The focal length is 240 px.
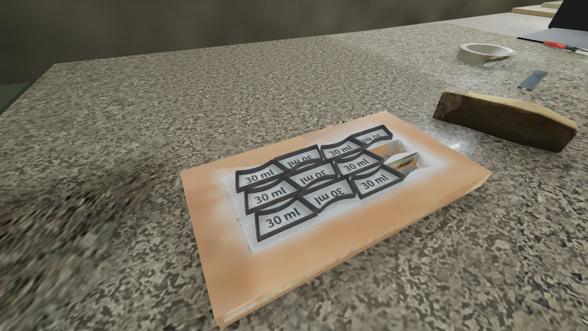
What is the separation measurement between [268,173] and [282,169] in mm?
14

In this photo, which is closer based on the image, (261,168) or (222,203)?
(222,203)

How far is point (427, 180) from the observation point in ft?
0.709

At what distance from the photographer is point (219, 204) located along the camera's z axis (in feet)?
0.640

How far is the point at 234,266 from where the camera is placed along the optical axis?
0.155 metres

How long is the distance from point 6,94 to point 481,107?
0.728 metres

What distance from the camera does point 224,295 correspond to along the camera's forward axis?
14.2 centimetres

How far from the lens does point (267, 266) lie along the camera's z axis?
155 millimetres

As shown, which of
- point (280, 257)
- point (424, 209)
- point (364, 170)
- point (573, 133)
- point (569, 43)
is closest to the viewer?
point (280, 257)

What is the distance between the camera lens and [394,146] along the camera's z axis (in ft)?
0.887

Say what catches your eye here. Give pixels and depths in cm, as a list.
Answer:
- wooden block (549, 132): 26.5 cm
- blue strip (527, 84): 42.5 cm
- orange board (294, 191): 20.7 cm
- marker pen (578, 50): 56.8 cm

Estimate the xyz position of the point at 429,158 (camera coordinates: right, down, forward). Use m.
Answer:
(0.136, -0.007, 0.239)

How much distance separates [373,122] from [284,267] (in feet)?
0.693

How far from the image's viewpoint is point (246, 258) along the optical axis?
15.9 centimetres

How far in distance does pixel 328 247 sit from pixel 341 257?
0.042 feet

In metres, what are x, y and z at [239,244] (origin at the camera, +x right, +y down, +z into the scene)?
(-0.039, 0.056, 0.168)

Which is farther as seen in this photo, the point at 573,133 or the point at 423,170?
the point at 573,133

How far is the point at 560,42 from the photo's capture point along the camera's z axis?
63.8cm
